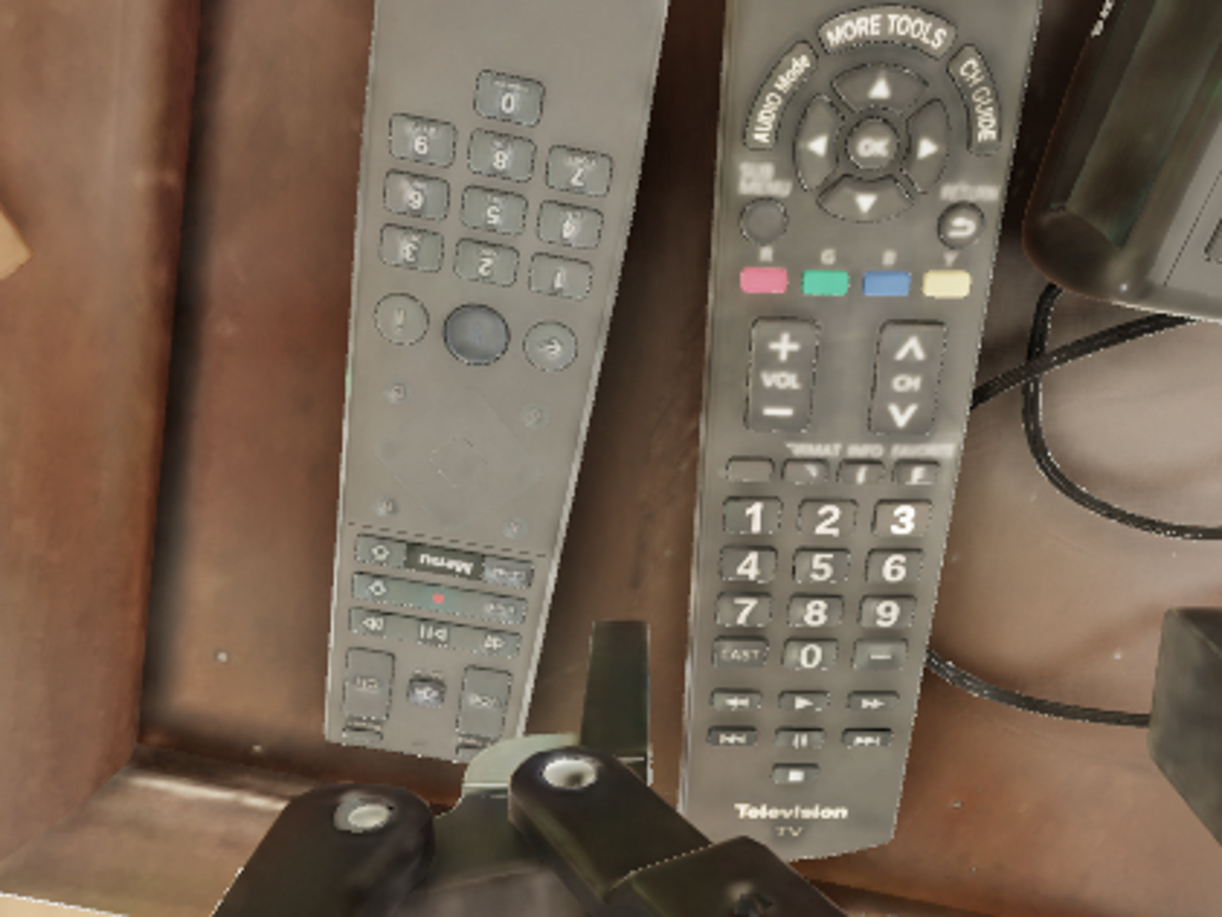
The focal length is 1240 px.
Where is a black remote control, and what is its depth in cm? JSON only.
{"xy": [863, 459], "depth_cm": 23.4}
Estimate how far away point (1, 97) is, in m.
0.201
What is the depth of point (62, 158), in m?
0.210
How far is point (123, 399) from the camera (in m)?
0.241
